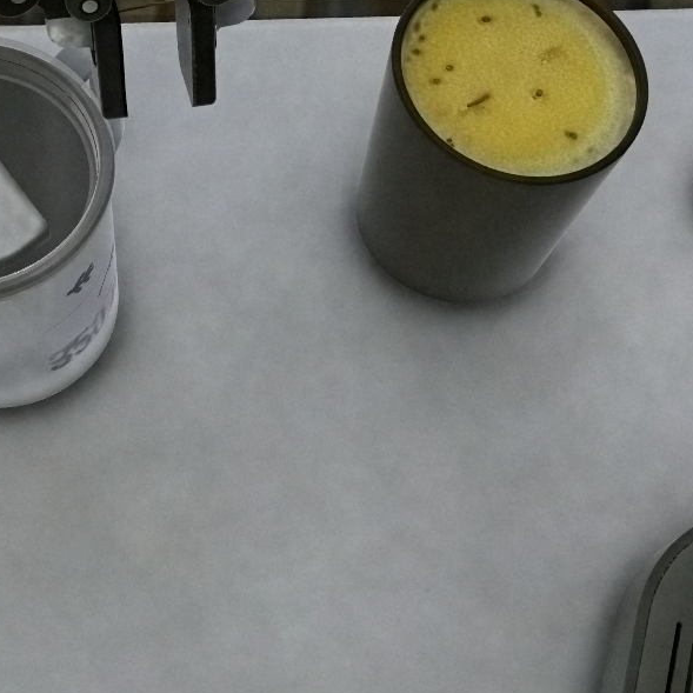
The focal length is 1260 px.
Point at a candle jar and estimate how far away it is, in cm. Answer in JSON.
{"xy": [457, 184], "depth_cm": 41.7}
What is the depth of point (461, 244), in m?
0.450
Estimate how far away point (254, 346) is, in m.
0.485
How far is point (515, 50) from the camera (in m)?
0.433
